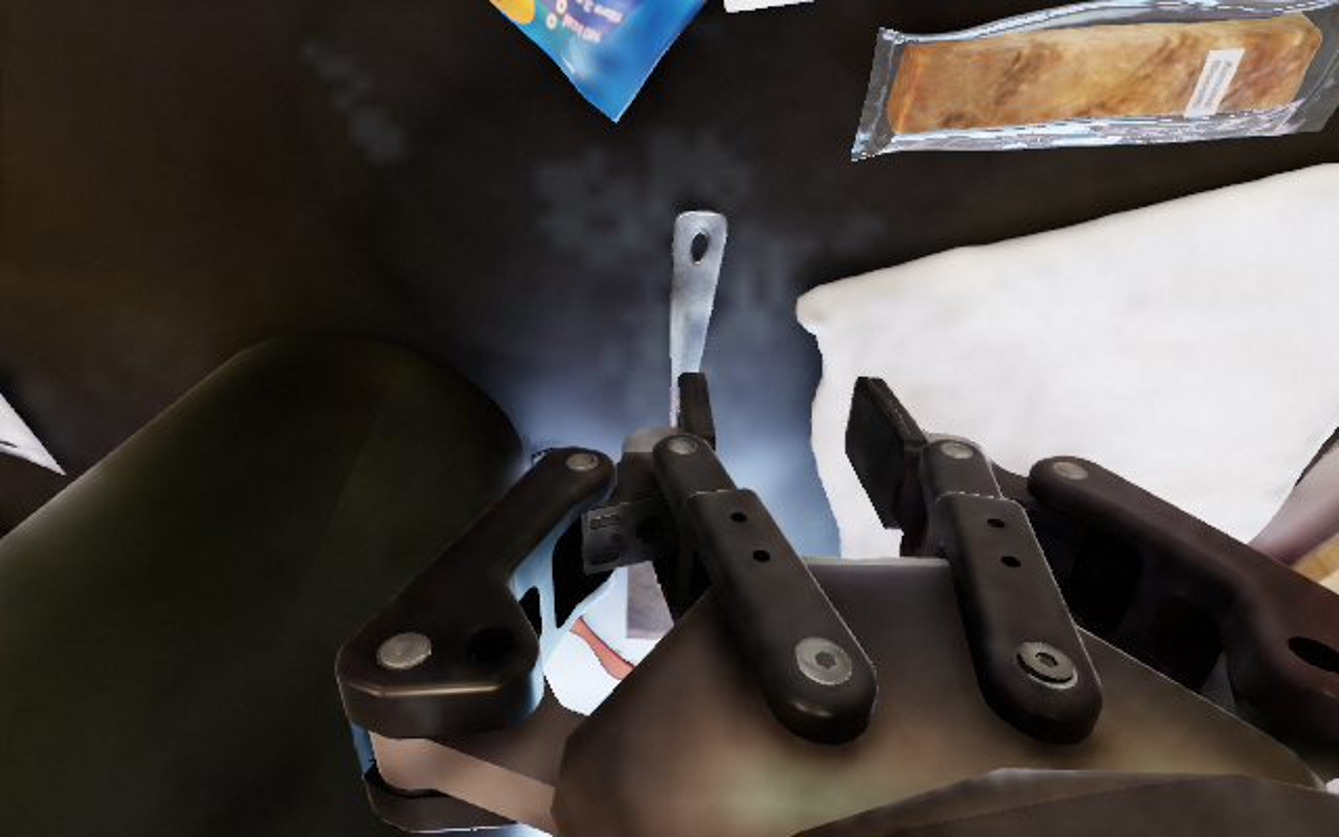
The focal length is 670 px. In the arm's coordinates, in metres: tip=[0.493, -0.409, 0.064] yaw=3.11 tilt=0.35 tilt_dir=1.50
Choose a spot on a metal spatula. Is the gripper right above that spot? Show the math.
Metal spatula: at (687, 354)
Spot straight below the gripper: (744, 184)
Error right in the image ~ -0.017 m
Error up in the image ~ -0.084 m
Image right, in the arm's axes = (cos(yaw), sin(yaw)) = (cos(3.11), sin(3.11)) = (-1.000, 0.032)
Image up, in the arm's axes = (-sin(yaw), cos(yaw)) = (-0.032, -1.000)
Move = error right * image right + error up * image up = -0.017 * (-1.000, 0.032) + (-0.084) * (-0.032, -1.000) = (0.020, 0.083) m
Target = tip + move = (0.493, -0.409) + (0.020, 0.083) = (0.513, -0.326) m
Length of the move = sqrt(0.020**2 + 0.083**2) = 0.085 m
Lined up (within 0.02 m)? 0.085 >= 0.02, so no
